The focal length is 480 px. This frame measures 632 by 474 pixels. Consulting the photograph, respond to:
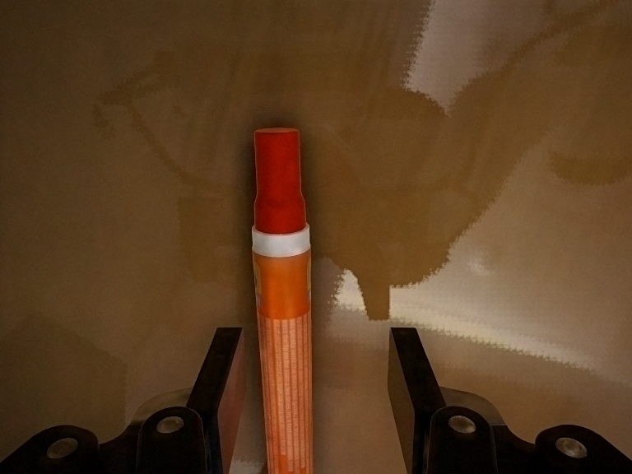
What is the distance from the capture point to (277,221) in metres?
0.130

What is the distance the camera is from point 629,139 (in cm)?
14.1

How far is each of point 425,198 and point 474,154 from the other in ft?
0.062

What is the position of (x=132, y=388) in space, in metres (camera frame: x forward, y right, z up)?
(0.165, -0.063, -0.052)

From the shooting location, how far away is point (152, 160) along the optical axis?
0.140 meters

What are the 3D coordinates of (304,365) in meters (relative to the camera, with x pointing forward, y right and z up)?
(0.147, -0.004, -0.040)

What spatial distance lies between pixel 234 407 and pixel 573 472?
76 mm

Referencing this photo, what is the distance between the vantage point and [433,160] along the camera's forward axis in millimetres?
142

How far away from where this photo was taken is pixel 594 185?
0.146 metres

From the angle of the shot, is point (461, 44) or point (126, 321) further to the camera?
point (126, 321)

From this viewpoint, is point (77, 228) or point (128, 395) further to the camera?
point (128, 395)

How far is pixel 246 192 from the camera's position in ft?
0.471

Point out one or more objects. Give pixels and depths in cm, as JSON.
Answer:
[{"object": "orange marker", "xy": [279, 358], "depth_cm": 14.3}]

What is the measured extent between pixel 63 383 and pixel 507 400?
0.155 metres

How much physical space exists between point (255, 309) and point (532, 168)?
0.096 m

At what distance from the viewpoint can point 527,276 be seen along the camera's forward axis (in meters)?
0.155

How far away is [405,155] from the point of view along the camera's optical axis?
141 mm
